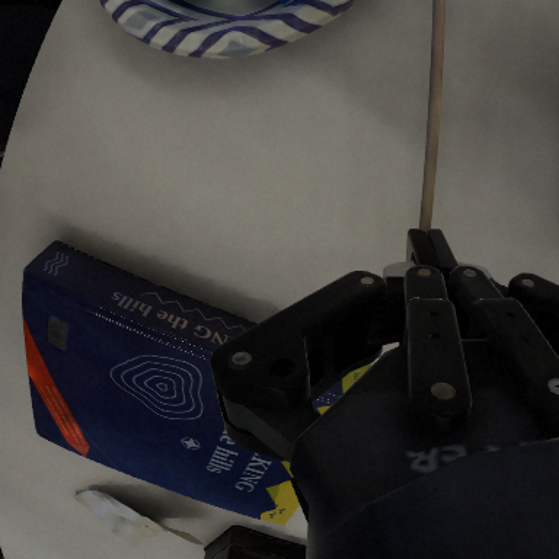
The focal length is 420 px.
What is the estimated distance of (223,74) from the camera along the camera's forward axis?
202 mm

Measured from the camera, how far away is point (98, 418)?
29.3 cm

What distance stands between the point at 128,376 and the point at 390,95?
233 mm

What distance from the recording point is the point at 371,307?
0.118 m

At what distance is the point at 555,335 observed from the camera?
0.112 meters

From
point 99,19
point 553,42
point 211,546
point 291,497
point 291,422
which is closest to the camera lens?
point 291,422

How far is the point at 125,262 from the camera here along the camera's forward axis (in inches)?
10.64

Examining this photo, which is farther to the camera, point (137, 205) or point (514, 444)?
point (137, 205)

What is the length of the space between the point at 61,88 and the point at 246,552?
478 mm

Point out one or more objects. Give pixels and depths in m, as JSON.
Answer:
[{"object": "wooden chopstick", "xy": [437, 47], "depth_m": 0.123}]

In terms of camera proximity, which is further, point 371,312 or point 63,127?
point 63,127

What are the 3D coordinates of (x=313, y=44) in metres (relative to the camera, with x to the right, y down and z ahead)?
(0.014, -0.118, 0.188)

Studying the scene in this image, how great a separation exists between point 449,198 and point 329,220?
0.227 feet

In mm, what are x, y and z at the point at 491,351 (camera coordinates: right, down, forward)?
(51, 18, 91)

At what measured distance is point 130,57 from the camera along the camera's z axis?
0.664 ft

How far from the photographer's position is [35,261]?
0.803 feet

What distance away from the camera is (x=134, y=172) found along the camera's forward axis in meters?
0.237

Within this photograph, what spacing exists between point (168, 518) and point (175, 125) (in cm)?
46.2
